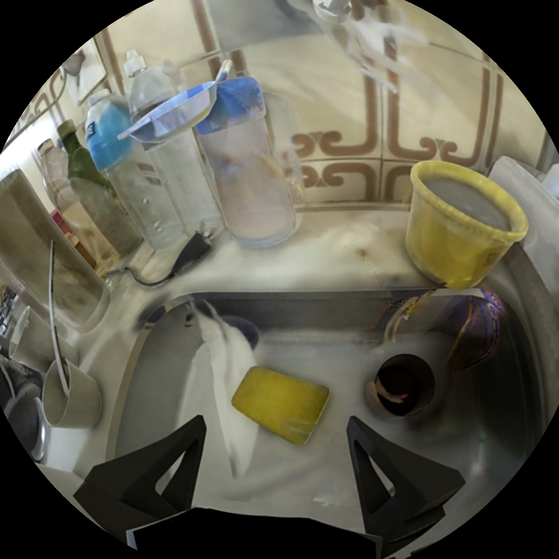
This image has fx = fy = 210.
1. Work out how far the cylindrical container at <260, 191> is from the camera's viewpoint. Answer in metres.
Around 0.176 metres
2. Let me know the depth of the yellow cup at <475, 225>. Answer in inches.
Around 3.5 inches
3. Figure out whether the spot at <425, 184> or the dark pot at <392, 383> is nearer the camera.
The spot at <425, 184>
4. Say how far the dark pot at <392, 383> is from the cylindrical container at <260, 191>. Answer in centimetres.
Around 27.1 centimetres
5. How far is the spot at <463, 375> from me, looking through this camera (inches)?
Around 7.7 inches
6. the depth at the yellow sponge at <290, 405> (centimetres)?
Around 21.4 centimetres
